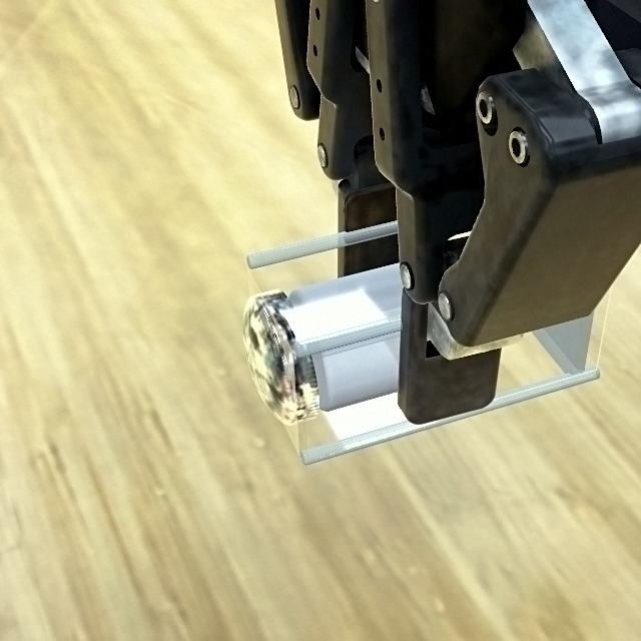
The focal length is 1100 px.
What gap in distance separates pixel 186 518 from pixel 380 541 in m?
0.053

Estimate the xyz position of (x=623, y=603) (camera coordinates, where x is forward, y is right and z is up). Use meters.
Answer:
(0.275, 0.076, -0.071)

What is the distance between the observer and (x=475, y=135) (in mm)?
205

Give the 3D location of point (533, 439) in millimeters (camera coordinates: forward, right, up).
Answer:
(319, 61, -34)

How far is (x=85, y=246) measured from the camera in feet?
1.301

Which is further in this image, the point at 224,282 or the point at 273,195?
the point at 273,195

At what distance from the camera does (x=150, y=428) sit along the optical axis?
32.6 cm

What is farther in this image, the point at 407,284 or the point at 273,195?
the point at 273,195

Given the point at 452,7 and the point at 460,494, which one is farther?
the point at 460,494

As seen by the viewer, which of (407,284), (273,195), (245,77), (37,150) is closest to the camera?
(407,284)

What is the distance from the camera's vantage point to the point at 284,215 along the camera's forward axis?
0.408 meters

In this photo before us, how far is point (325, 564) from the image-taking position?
0.941ft

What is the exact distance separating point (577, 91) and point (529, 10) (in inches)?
0.66

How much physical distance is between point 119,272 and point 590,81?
24.9cm

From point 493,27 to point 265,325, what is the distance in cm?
9.4

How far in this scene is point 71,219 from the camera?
410mm

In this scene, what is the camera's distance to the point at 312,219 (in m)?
0.405

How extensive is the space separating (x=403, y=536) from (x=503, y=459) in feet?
0.132

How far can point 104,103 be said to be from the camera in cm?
47.6

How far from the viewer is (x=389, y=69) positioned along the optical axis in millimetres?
192

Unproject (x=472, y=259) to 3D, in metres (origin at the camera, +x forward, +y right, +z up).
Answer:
(0.186, 0.026, 0.010)

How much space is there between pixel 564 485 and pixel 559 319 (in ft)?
0.378

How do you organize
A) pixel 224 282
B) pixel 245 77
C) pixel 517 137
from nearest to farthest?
pixel 517 137 < pixel 224 282 < pixel 245 77
